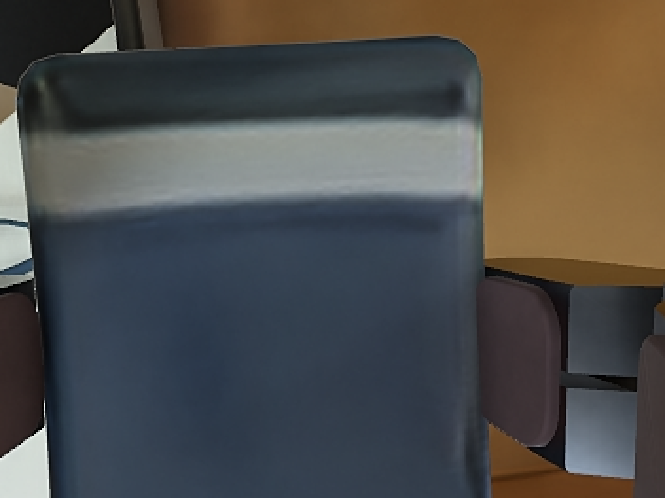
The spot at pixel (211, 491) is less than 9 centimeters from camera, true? No
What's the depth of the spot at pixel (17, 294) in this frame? ~14.9 centimeters
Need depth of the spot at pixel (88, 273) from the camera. ~15.4 centimeters
